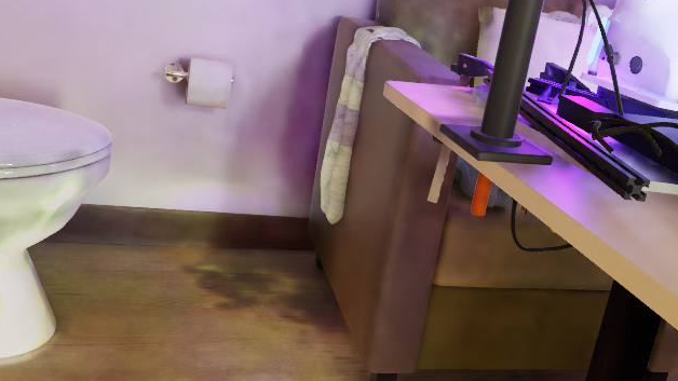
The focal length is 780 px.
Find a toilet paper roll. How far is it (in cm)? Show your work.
Pixel: (204, 77)
Opposite edges: (206, 106), (211, 60)
Size in the image = sqrt((211 - 206)^2 + (106 - 60)^2) = 46 px
Actual size ≈ 11.6 cm
Depth = focal length * actual size / size in the image = 780 * 11.6 / 46 = 196.7 cm
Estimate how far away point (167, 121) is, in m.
2.06
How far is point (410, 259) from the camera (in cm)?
150.1
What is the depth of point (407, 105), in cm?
103.4
